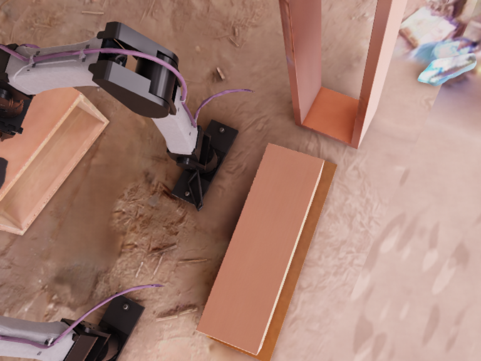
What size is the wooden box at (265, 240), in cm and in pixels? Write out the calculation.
Actual span ≈ 38.1 cm
Opposite edges: (226, 343), (300, 152)
Span in the image = √((300 - 226)² + (343 - 152)²) = 205 px
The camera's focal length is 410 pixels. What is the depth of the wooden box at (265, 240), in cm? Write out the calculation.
Distance = focal length × actual span / span in the image = 410 × 38.1 / 205 = 76.2 cm
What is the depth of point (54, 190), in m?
1.014
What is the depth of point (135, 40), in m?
0.586
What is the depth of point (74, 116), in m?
1.067
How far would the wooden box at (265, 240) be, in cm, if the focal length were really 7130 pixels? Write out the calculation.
Distance = focal length × actual span / span in the image = 7130 × 38.1 / 205 = 1325.1 cm
